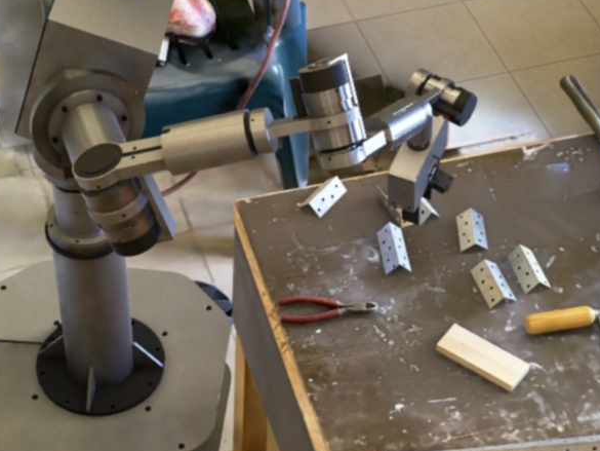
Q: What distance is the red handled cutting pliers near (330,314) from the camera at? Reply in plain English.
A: Estimated at 2.33 meters.
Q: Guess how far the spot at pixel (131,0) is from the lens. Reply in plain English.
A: I'd estimate 2.24 meters.
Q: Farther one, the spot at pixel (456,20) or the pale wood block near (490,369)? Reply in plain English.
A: Probably the spot at pixel (456,20).
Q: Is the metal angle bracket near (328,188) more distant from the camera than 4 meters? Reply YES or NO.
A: NO
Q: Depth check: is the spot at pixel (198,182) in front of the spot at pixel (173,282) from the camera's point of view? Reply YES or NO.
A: NO
